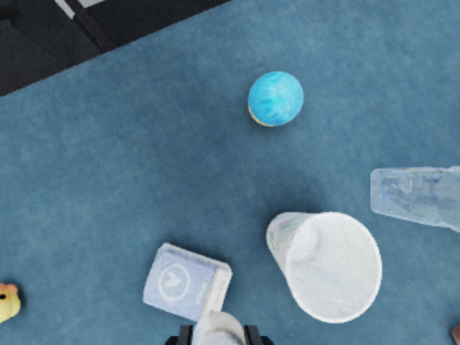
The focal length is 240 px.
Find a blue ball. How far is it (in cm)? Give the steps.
Location: (284, 104)
Opposite edges: (247, 98), (302, 98)
Span in pixels = 302 − 247 = 55 px
Physical span ≈ 4.9 cm
Distance from the camera = focal length × physical span / span in pixels = 240 × 4.9 / 55 = 21.4 cm
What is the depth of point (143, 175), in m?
0.258
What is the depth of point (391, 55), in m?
0.272
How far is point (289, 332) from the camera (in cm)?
24.3
